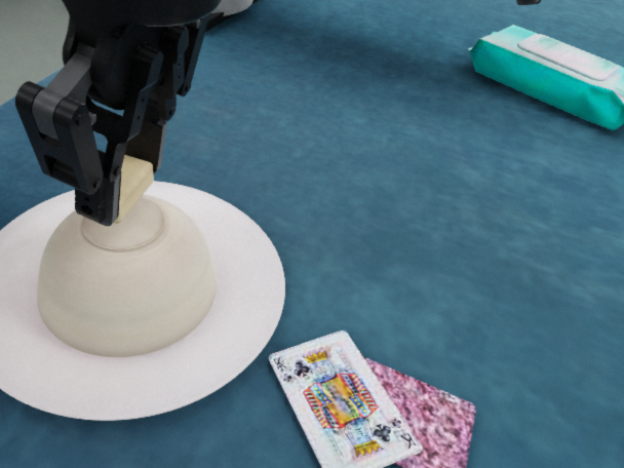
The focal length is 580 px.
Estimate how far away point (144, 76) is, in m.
0.252
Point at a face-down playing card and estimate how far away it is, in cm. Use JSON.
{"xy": [446, 423], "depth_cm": 33.3}
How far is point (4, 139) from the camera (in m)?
0.518
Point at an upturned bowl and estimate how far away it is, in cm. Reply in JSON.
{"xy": [150, 277], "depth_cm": 33.2}
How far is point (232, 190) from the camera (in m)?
0.486
